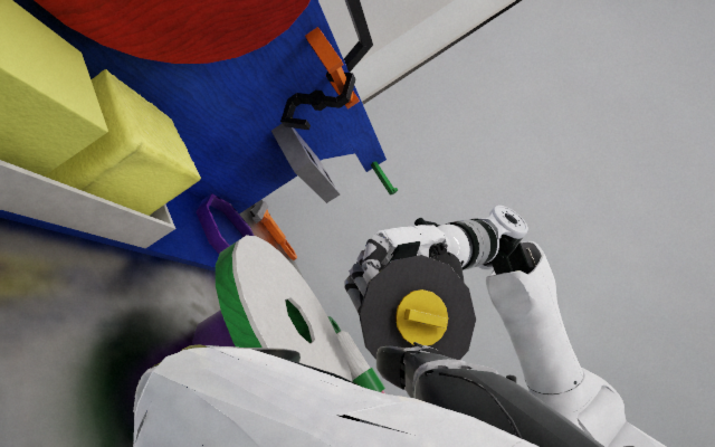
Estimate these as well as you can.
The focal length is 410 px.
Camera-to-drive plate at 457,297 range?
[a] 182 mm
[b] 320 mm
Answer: [b]
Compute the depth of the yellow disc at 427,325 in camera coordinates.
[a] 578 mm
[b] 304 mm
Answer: [b]
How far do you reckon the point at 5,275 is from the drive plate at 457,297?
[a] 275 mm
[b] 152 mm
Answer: [a]
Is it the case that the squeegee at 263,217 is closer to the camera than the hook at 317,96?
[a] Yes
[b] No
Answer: [b]
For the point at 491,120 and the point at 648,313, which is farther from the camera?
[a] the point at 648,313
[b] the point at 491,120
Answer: [b]
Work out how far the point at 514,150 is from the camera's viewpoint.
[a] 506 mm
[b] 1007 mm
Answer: [b]
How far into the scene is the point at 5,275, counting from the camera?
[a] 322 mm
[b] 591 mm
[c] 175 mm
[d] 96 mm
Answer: [c]
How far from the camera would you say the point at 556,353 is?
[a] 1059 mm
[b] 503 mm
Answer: [b]
